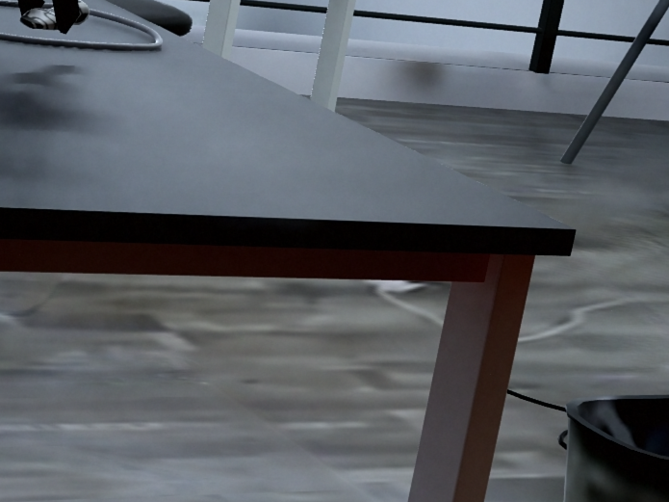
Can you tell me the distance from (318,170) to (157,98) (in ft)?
0.816

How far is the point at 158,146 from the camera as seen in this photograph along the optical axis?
7.092ft

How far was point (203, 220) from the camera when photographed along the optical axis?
6.393 ft

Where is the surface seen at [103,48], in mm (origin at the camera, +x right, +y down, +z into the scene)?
(-242, -212, 2569)

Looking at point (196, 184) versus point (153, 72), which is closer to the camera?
point (196, 184)

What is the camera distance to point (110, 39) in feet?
8.660

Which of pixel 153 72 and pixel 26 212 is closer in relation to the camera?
pixel 26 212

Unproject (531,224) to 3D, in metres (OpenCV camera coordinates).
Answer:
(0.173, -0.024, 2.146)

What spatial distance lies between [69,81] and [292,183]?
1.154 ft

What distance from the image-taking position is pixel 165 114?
2.308 metres

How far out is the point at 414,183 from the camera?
7.275ft

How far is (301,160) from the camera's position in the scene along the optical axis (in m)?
2.222

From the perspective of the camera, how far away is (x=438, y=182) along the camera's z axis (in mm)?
2242

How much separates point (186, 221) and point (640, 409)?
2.000 m

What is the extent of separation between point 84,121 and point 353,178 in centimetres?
24.9

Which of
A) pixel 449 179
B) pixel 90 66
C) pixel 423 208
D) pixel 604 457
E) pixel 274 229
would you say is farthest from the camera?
pixel 604 457

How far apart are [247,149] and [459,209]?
21.0 centimetres

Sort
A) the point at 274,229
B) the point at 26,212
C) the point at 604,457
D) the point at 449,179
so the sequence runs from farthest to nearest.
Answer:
the point at 604,457
the point at 449,179
the point at 274,229
the point at 26,212

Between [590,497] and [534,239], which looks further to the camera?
[590,497]

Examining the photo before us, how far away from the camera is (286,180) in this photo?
2128 mm

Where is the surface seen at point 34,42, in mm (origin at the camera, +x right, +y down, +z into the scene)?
(-309, -214, 2523)

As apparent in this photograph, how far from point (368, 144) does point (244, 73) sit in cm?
28.6

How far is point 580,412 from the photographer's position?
374.4 centimetres
